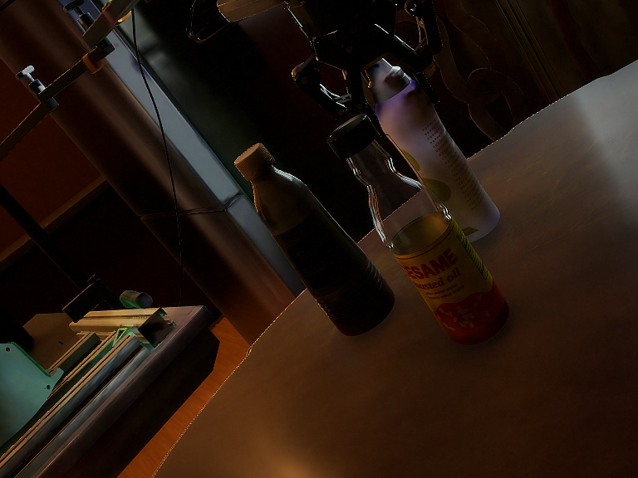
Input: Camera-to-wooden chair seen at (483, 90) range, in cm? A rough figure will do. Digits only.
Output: 132
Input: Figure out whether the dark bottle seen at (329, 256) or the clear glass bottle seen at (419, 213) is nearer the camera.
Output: clear glass bottle
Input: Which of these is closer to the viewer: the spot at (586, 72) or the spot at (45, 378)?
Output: spot at (45, 378)
